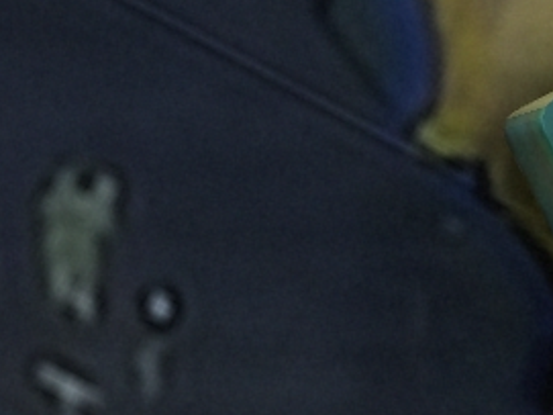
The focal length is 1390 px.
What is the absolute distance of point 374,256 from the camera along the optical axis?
163 mm

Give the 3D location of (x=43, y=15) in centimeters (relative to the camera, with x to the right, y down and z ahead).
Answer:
(-2.7, -2.2, 15.8)

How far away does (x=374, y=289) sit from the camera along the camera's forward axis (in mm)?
163

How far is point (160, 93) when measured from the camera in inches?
6.29

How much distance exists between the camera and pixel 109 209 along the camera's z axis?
0.520 feet

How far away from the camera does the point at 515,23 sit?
0.17m

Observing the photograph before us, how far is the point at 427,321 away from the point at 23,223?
0.158 ft

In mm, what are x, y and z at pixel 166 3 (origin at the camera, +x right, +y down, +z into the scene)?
(-13, -24, 160)

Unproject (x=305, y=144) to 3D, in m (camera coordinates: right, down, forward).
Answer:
(0.003, -0.007, 0.162)

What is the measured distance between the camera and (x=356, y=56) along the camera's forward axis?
0.16 metres

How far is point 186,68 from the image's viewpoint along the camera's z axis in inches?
6.32

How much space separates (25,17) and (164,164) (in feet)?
0.08

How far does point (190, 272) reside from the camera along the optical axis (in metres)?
0.16

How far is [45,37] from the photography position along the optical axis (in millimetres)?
158
